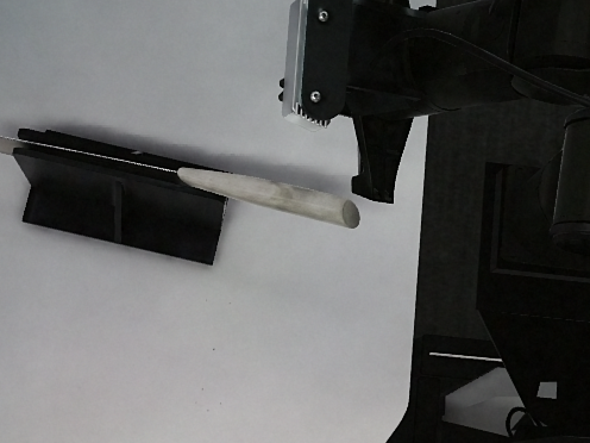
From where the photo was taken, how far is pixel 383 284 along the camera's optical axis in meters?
1.01

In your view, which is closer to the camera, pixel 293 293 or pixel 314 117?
pixel 314 117

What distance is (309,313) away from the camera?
100.0 centimetres

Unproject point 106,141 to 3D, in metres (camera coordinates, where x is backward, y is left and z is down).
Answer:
(-1.012, 0.156, -0.066)

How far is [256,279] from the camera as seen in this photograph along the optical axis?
1001 millimetres

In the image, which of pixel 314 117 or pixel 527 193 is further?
pixel 527 193

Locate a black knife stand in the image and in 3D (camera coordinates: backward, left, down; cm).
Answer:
(164, 230), at (-99.6, 10.6, 0.7)

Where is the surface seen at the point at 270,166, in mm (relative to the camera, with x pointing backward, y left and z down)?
(-1020, 20, -46)

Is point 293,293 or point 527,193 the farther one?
point 293,293

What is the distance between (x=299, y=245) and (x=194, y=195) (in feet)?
0.49

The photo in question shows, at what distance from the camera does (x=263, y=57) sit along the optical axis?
40.79 inches

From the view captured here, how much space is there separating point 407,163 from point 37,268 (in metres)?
0.32

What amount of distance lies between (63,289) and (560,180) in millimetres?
401

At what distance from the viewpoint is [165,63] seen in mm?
1028

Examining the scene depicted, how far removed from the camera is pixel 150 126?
1017 millimetres

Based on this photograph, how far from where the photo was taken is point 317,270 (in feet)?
3.30

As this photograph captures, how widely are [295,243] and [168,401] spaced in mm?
165

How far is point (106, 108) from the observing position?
101.7 cm
